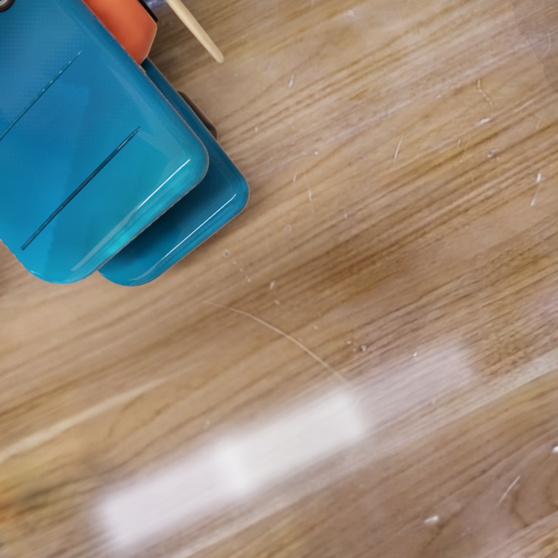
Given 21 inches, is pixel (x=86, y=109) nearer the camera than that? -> Yep.
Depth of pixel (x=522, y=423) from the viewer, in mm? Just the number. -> 387
